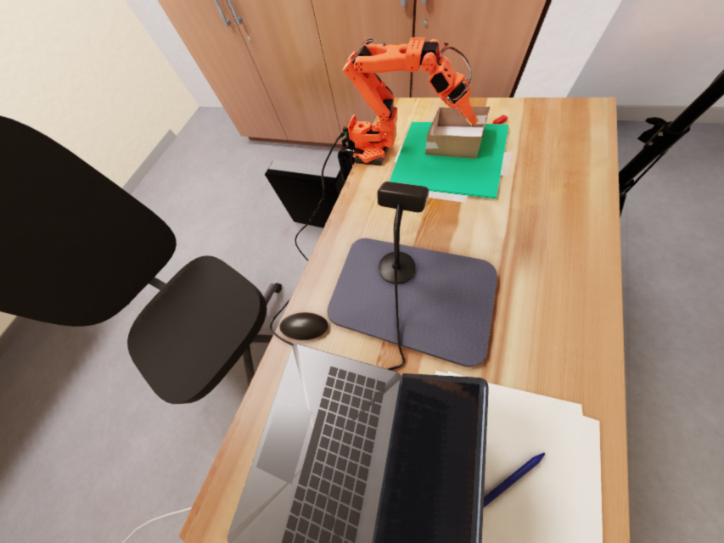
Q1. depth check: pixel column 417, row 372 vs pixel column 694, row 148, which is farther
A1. pixel column 694, row 148

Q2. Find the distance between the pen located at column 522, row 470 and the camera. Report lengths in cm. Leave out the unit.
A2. 39.6

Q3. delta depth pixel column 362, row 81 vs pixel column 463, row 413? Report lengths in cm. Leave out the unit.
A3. 27.5

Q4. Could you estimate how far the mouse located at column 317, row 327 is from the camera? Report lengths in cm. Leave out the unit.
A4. 50.4

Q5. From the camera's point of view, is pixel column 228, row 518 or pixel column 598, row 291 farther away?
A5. pixel column 598, row 291

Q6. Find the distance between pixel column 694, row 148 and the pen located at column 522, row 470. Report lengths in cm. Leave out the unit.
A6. 198.3

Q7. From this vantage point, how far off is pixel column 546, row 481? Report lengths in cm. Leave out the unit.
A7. 39.5

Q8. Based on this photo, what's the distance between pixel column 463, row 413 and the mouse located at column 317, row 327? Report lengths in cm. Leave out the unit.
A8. 30.2

